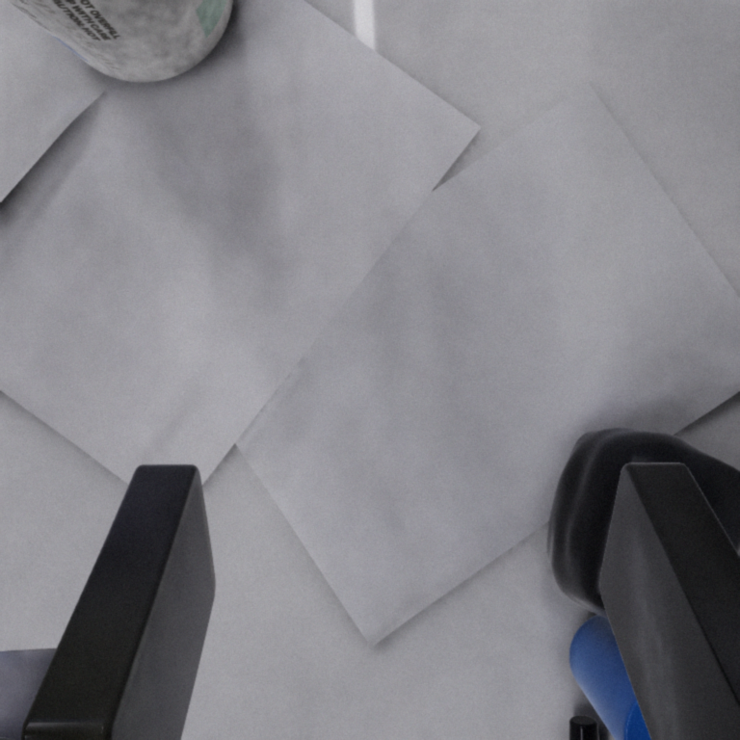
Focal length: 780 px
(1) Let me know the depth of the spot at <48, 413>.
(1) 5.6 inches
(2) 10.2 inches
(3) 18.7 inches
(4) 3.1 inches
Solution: 2
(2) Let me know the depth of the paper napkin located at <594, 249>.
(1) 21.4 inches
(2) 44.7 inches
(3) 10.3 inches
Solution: 3
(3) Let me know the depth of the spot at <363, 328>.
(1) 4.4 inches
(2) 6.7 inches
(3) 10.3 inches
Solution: 3
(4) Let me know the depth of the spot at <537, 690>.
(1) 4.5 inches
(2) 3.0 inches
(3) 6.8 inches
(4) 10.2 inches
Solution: 4
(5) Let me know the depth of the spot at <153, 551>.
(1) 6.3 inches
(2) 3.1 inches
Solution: 2
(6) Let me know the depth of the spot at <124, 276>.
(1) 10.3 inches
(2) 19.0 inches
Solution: 1
